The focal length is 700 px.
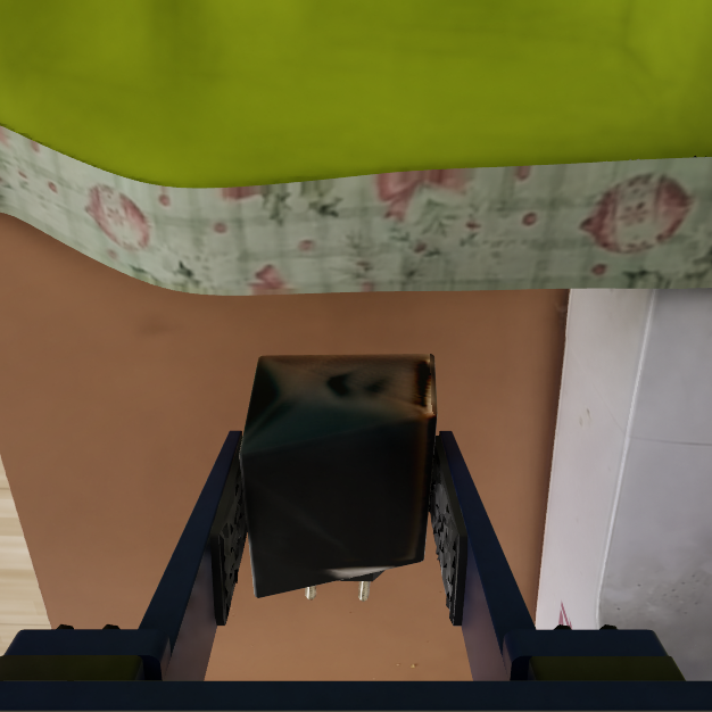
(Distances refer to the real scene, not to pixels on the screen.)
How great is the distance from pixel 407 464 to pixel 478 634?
51mm

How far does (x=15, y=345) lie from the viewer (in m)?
0.310

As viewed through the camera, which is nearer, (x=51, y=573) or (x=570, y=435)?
(x=570, y=435)

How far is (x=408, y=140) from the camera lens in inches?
7.53

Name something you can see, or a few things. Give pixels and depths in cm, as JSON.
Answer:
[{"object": "patterned fabric strip", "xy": [241, 231], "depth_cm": 20.9}, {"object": "black box", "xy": [332, 448], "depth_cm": 18.0}]

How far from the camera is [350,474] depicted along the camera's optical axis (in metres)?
0.186

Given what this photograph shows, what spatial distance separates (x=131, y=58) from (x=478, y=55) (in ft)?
0.348

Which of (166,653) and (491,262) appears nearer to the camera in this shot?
(166,653)

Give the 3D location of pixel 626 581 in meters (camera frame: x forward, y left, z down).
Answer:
(0.288, -0.110, 0.092)

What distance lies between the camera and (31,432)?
1.112 feet

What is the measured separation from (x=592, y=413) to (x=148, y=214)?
0.598 ft

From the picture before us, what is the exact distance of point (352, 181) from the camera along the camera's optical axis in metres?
0.196

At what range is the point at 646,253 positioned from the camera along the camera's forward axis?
20.0cm

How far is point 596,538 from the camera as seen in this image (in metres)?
0.290

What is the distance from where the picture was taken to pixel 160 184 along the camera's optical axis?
0.209 meters

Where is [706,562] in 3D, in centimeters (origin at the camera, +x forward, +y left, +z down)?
(27.3, -13.5, 7.9)

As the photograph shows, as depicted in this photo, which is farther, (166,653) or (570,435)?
(570,435)

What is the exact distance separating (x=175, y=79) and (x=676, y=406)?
193mm
